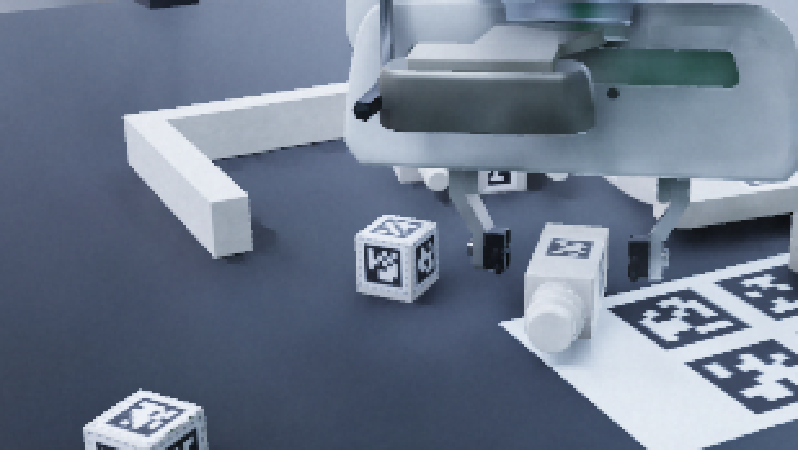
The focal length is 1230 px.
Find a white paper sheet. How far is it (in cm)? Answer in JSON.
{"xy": [667, 376], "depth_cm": 51.1}
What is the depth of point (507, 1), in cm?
52.4
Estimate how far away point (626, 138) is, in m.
0.52
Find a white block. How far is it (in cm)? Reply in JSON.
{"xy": [569, 280], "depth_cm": 53.4}
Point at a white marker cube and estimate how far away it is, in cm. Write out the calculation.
Position in the image: (401, 270)
Endpoints: (356, 258), (438, 258)
Size in pixels = 438 - 356 = 82 px
Real size ≈ 4.0 cm
Distance = focal length × real size / size in pixels = 1230 × 4.0 / 82 = 60.0 cm
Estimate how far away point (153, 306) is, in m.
0.58
